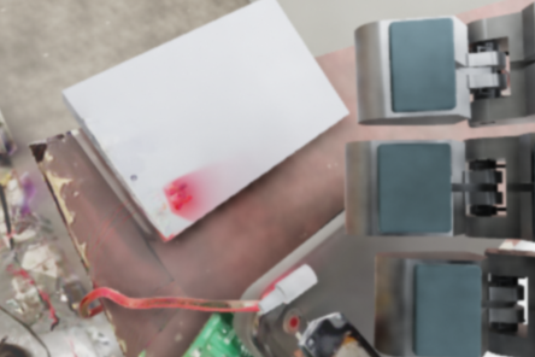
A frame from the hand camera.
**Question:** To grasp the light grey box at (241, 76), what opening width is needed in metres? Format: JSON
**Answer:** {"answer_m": 0.08}

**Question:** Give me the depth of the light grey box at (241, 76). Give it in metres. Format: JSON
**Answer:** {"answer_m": 0.24}

